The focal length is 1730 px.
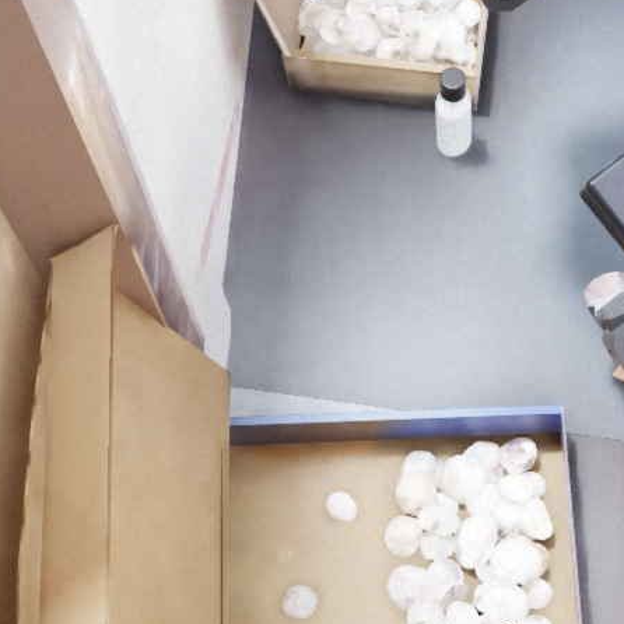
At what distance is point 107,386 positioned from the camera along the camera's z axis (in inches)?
30.44

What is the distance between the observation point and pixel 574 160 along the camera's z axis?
1.100 meters

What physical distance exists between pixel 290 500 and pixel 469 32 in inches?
12.63

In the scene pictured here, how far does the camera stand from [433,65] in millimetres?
1084

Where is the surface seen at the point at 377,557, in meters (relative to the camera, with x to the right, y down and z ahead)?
(0.038, 0.144, 1.009)

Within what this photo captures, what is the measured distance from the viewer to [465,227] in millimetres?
1088

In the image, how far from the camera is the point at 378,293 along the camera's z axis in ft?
3.529

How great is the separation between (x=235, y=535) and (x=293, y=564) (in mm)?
39

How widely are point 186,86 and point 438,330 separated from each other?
23.0cm

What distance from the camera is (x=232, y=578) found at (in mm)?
1011

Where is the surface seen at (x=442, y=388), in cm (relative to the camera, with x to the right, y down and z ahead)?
(8.0, 4.6, 104.8)

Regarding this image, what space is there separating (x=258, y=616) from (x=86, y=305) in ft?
0.909

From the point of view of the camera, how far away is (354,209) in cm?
109.9

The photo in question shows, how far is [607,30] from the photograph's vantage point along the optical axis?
3.720 feet

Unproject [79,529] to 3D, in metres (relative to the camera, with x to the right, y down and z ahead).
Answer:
(-0.102, 0.095, 0.760)

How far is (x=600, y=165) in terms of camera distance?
1.097m

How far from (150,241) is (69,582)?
19.9cm
